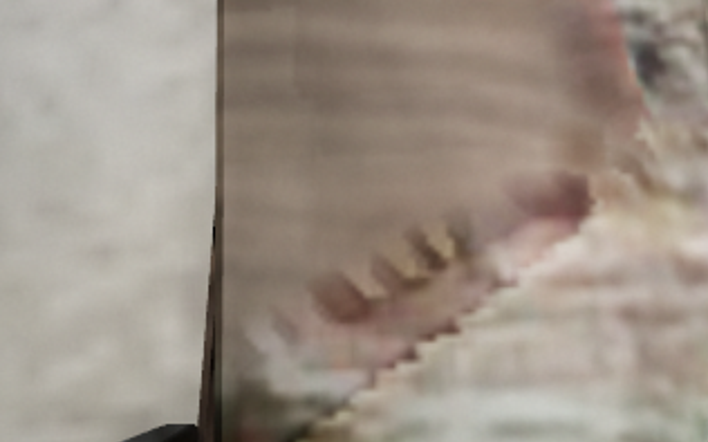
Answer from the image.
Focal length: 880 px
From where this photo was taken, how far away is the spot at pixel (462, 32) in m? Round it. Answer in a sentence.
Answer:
The spot at pixel (462, 32) has a depth from the camera of 0.07 m.
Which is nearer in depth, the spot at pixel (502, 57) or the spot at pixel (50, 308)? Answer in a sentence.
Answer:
Depth-wise, of the spot at pixel (502, 57) and the spot at pixel (50, 308), the nearer is the spot at pixel (502, 57).
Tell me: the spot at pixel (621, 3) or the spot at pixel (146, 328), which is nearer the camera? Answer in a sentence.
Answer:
Looking at the spot at pixel (621, 3) and the spot at pixel (146, 328), the camera sits closer to the spot at pixel (621, 3).
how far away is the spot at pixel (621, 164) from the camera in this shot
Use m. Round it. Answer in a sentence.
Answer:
The spot at pixel (621, 164) has a depth from the camera of 0.06 m.
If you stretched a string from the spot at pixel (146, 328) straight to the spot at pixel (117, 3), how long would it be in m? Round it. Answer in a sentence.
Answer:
The straight-line distance between the spot at pixel (146, 328) and the spot at pixel (117, 3) is 0.04 m.
